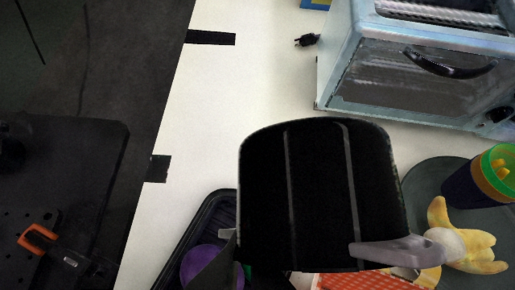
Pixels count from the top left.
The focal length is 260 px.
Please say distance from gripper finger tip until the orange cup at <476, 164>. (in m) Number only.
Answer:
0.364
